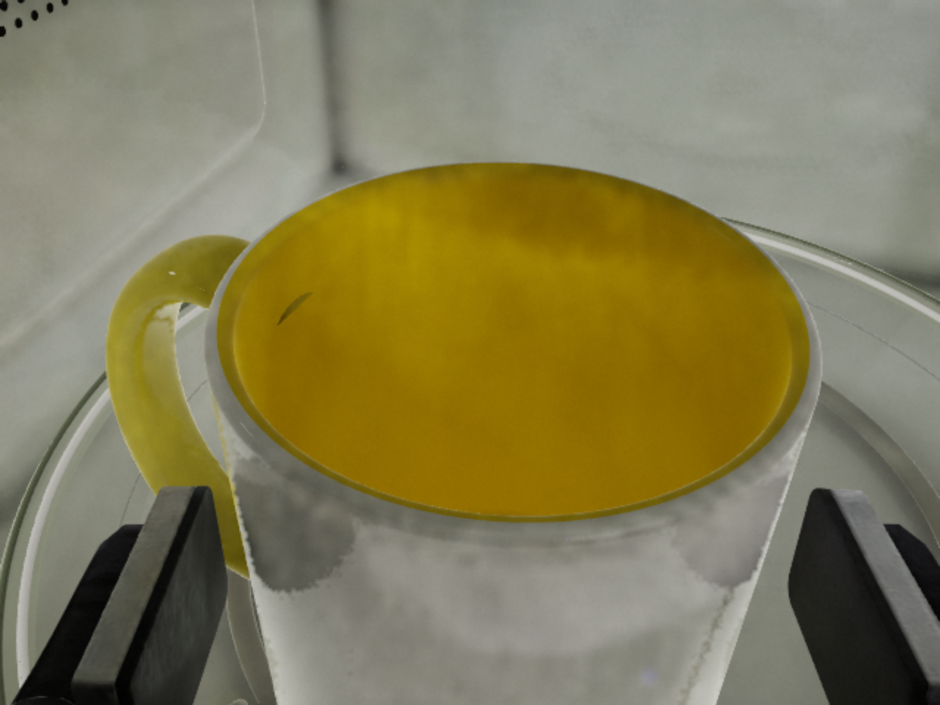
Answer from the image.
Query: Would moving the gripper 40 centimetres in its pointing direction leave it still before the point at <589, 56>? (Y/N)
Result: N
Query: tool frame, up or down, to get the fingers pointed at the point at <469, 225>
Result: up
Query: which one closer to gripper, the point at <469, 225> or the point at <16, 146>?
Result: point at <469, 225>
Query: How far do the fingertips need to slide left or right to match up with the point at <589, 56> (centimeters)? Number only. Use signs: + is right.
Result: 3
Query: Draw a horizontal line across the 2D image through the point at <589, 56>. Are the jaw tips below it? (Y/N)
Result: Y
